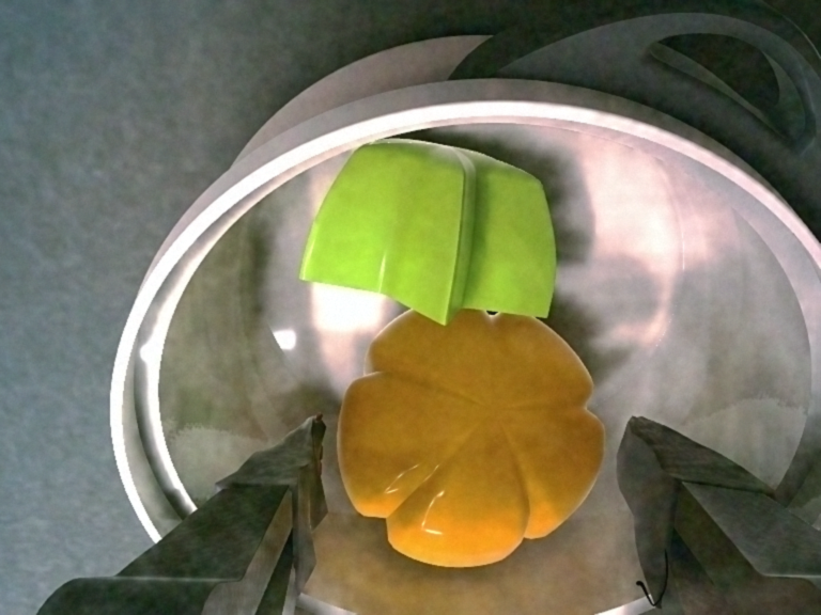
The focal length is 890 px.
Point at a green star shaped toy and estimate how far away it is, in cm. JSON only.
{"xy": [498, 246], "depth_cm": 15.4}
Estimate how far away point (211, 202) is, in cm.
11.8
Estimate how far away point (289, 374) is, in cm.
19.9
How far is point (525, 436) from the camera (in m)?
0.157
